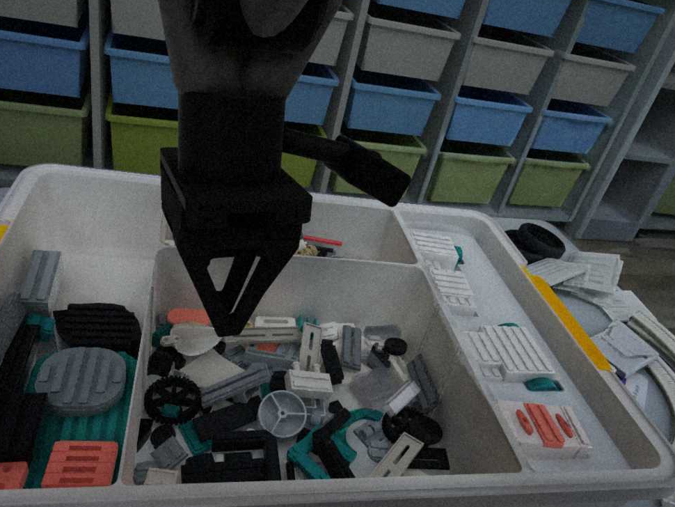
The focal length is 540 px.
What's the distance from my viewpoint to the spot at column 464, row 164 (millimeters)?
About 1877mm.
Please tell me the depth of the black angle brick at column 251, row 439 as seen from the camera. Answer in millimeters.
About 339mm.
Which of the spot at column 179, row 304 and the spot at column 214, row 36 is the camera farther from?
The spot at column 179, row 304.
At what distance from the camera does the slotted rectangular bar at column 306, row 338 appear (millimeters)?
About 427mm.
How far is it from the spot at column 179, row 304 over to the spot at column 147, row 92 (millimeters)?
About 1203mm.
